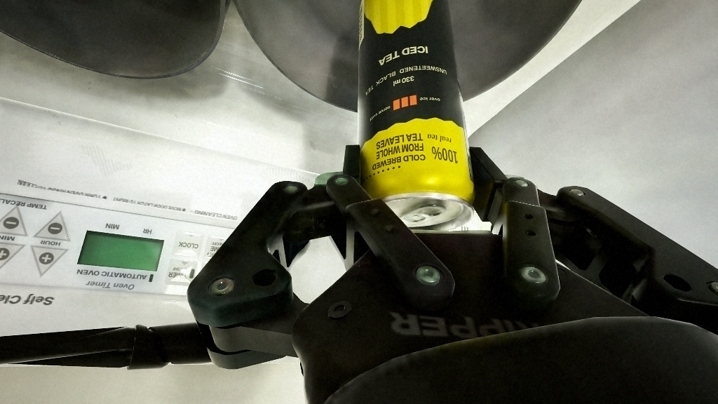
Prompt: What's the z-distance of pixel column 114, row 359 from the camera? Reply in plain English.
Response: Pixel column 114, row 359 sits about 3.3 inches away.

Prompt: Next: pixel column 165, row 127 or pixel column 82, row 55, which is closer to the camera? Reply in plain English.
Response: Going with pixel column 82, row 55.

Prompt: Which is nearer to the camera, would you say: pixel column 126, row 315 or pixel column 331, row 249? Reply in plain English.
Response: Looks like pixel column 126, row 315.

